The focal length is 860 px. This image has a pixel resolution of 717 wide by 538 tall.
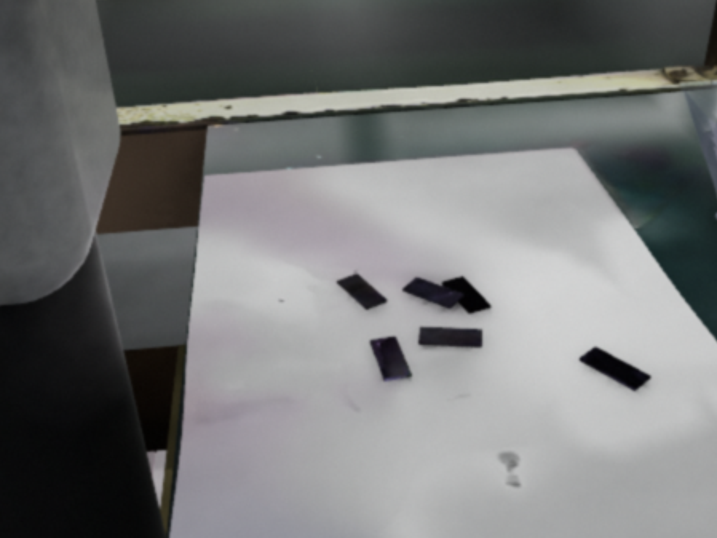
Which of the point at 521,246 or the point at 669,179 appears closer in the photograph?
the point at 521,246

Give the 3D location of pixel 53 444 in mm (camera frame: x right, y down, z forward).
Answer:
(-167, 96, 471)

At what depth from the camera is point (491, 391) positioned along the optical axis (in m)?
0.512

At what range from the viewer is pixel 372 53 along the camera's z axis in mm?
1038

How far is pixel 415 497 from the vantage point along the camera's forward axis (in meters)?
0.445

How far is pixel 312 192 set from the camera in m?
0.733

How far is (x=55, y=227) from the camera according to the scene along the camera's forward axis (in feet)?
1.233

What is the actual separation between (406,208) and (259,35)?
504 millimetres

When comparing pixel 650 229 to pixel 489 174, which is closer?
pixel 650 229

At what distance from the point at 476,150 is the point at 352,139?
0.394ft

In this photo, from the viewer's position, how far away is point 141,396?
141.8 cm

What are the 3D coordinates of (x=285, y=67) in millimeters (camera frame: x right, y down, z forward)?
(-86, -235, 1006)

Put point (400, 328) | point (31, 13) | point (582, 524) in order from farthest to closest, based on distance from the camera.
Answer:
point (400, 328) > point (582, 524) > point (31, 13)

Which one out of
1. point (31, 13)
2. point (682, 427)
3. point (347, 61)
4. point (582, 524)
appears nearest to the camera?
point (31, 13)

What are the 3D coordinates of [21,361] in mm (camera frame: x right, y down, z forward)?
(-171, 47, 437)

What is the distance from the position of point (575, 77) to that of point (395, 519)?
2.113ft

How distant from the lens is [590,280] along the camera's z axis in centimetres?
60.8

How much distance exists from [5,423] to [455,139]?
0.502 meters

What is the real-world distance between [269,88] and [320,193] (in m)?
0.268

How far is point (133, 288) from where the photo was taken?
6.479ft

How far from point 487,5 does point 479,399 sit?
822mm

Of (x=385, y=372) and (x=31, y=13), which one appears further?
(x=385, y=372)

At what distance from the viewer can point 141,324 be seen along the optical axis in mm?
1854
